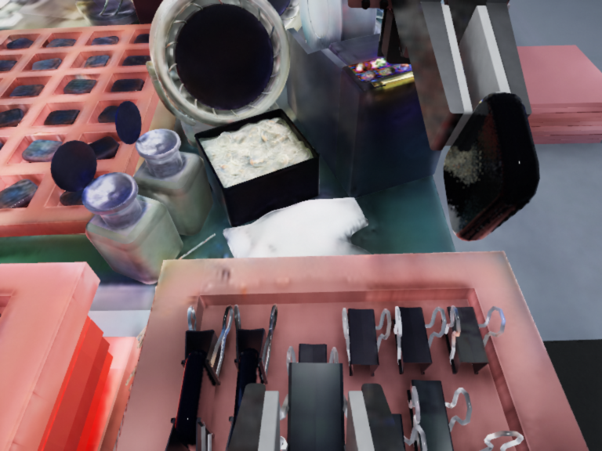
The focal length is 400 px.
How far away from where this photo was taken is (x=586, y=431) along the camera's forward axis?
0.559 metres

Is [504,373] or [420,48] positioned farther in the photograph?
[504,373]

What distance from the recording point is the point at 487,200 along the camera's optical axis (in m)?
0.108

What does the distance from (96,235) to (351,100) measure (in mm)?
240

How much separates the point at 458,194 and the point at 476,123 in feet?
0.077

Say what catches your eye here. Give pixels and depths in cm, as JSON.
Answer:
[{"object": "clip", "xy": [359, 340], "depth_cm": 21.5}, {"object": "black open box", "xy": [266, 190], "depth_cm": 38.5}]

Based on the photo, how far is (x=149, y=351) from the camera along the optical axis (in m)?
0.221

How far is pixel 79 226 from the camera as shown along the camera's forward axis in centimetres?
39.2

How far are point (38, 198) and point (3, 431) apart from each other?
0.982 feet

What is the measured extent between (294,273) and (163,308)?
8.1 cm

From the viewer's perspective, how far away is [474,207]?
0.381 feet

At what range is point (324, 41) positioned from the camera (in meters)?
0.439

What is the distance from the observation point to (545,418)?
0.635ft

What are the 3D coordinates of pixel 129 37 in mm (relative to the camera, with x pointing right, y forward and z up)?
(-274, 637, 302)

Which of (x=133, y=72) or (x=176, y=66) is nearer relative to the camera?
(x=176, y=66)

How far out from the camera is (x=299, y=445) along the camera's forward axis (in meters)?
0.103

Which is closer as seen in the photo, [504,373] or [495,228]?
[495,228]

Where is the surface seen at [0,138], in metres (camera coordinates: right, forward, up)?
(-0.360, 0.477, 0.105)
